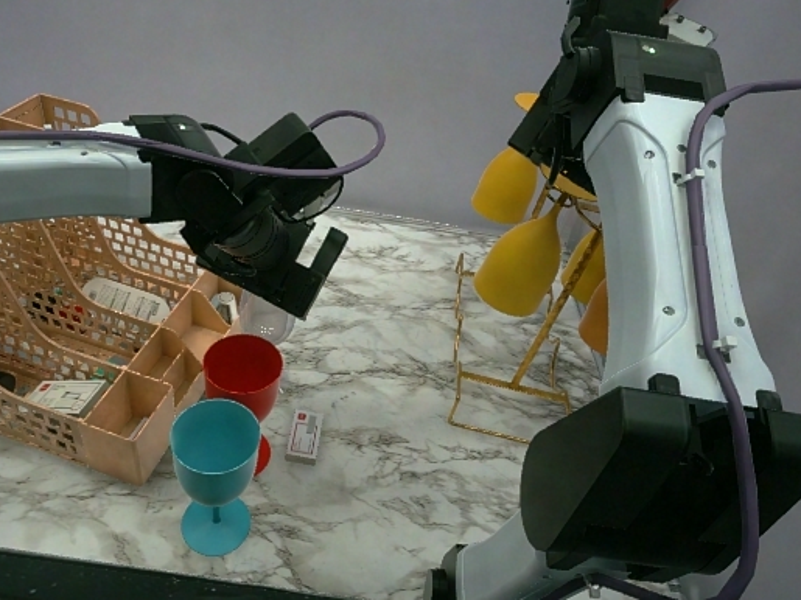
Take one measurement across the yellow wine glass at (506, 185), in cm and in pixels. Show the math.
Real span: about 8.0 cm
Opposite edges: (482, 175), (533, 198)
Span in pixels = sqrt((533 - 482)^2 + (198 - 175)^2) = 56 px
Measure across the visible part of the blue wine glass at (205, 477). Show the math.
Real span: about 6.9 cm
Opposite edges: (177, 477), (251, 477)
Span in pixels = 251 - 177 = 74 px
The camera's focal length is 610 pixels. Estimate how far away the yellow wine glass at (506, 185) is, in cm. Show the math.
Depth = focal length * real span / span in pixels = 610 * 8.0 / 56 = 87.1 cm
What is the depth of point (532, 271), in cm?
66.6
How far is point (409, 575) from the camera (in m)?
0.664
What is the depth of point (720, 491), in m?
0.307
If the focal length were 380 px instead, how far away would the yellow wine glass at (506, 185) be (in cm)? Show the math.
Depth = focal length * real span / span in pixels = 380 * 8.0 / 56 = 54.3 cm
